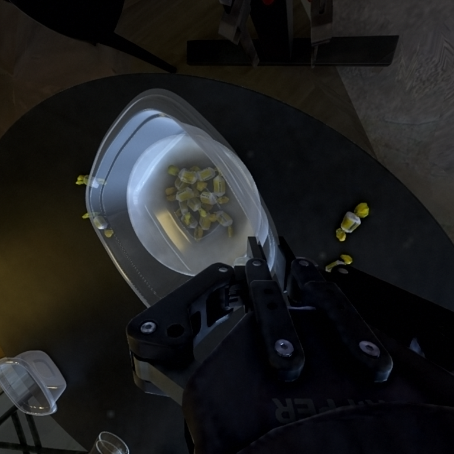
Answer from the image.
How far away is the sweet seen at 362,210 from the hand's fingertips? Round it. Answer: 17 cm, roughly.
